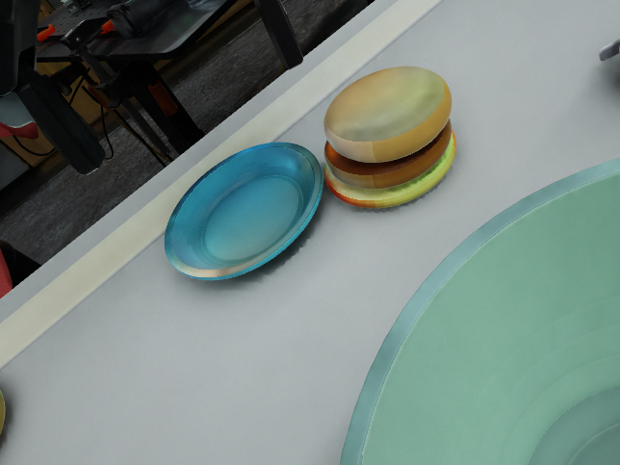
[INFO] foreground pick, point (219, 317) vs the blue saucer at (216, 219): point (219, 317)
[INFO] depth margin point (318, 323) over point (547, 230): 0.10m
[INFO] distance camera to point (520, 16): 0.28m
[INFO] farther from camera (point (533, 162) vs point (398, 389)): point (533, 162)
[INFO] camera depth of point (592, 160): 0.20m
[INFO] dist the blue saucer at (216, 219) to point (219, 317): 0.07m
